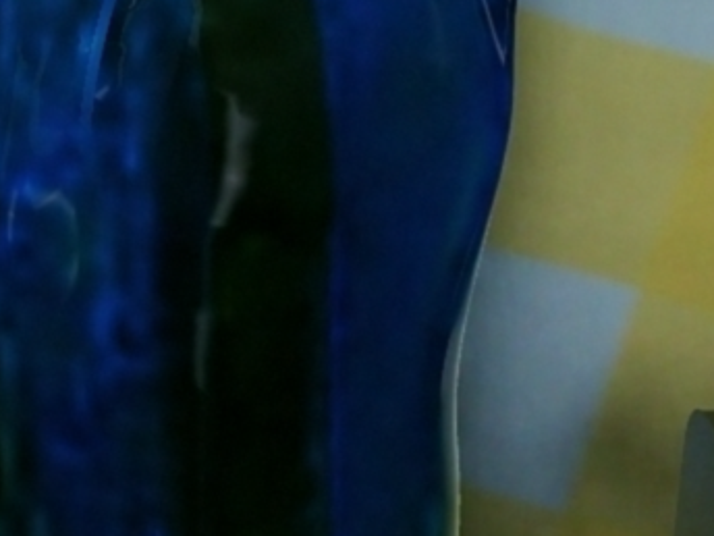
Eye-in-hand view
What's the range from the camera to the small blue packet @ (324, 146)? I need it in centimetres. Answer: 12.8cm
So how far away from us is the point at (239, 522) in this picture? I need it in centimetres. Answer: 13.5cm
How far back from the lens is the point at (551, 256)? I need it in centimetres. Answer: 16.6cm
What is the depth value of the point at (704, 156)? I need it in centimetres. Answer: 16.4cm
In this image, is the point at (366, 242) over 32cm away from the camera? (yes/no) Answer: no
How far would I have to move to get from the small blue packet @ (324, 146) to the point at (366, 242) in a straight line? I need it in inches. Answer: 0.4in
